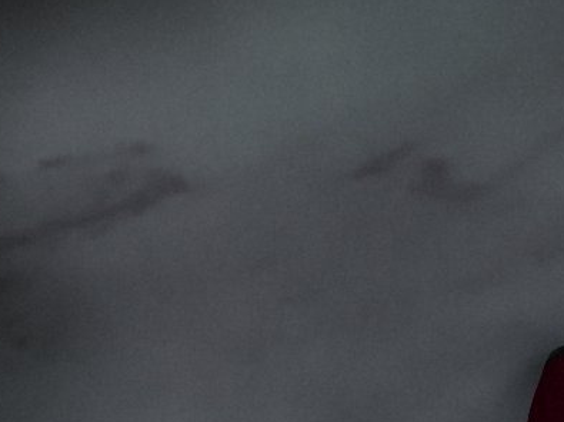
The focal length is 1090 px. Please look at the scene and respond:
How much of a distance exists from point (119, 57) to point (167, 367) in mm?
112

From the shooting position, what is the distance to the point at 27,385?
0.342m

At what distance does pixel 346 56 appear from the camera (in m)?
0.385

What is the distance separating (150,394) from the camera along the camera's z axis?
0.341m

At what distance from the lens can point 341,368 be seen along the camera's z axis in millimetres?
345

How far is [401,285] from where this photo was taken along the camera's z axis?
356 mm

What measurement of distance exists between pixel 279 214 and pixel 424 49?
82mm

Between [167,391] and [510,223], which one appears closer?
[167,391]

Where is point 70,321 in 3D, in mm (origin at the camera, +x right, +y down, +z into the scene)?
(-68, 35, 349)

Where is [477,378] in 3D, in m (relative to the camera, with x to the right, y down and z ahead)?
(0.062, 0.053, 0.345)

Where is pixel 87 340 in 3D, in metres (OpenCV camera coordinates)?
(-0.062, 0.041, 0.347)

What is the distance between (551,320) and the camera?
353 mm

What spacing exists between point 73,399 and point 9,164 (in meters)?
0.084

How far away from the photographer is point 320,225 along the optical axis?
0.362 meters

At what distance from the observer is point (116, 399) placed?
13.41 inches

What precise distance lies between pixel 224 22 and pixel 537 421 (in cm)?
18.0

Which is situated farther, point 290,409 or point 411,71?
point 411,71

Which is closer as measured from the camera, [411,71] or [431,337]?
[431,337]

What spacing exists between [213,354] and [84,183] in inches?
2.89

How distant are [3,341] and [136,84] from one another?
99 millimetres

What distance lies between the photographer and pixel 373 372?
1.133 feet
